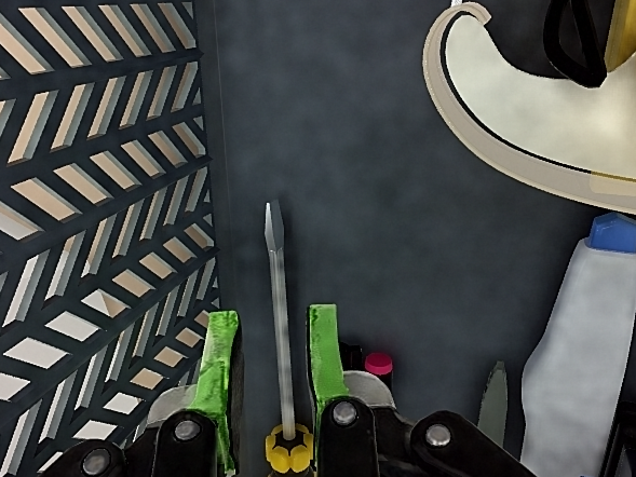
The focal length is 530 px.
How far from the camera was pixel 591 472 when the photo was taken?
164 millimetres

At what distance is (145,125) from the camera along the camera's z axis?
0.481 feet

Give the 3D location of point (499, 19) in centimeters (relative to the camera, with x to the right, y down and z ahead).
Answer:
(4.8, -5.7, 13.9)

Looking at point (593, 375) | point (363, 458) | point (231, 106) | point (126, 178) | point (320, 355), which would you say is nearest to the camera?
point (363, 458)

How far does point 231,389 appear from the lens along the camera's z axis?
0.12m

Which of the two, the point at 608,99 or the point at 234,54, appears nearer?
the point at 608,99

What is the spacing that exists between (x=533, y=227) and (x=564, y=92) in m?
0.05

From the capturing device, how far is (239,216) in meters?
0.19

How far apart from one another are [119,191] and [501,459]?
0.11m

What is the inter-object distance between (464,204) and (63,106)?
0.11m

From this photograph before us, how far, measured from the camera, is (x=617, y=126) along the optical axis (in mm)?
117

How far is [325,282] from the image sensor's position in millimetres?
186

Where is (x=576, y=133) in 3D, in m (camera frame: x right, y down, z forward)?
(0.059, -0.024, 0.121)

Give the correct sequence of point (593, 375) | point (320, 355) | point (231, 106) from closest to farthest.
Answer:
1. point (320, 355)
2. point (593, 375)
3. point (231, 106)

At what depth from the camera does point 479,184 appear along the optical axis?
15.6 cm

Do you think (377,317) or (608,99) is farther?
(377,317)

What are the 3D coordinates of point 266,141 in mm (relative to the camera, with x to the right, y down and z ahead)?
(-17, -32, 173)

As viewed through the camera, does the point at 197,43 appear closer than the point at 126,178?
Yes

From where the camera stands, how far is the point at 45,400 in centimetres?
12.5

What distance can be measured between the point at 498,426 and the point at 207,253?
0.381 feet

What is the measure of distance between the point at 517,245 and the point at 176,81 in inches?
4.48

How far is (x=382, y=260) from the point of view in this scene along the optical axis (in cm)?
17.6

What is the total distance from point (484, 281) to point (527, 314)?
1.7cm
